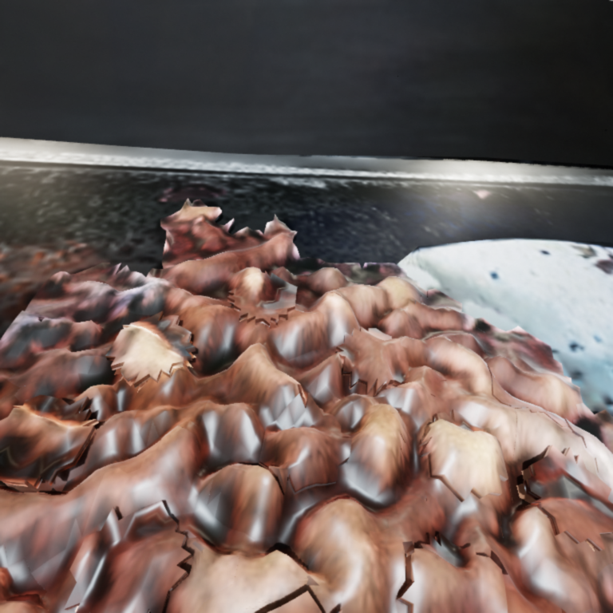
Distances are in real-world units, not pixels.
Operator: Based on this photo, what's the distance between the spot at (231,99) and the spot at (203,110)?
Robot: 15 millimeters.
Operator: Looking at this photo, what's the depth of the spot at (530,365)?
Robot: 139 millimeters.
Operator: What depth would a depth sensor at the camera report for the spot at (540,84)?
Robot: 214 millimeters.
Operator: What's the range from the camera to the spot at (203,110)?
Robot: 201 millimeters.
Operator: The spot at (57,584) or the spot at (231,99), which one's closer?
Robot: The spot at (57,584).
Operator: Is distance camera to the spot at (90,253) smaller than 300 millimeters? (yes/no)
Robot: Yes.
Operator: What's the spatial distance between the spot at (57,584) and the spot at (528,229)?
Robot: 227 millimeters.
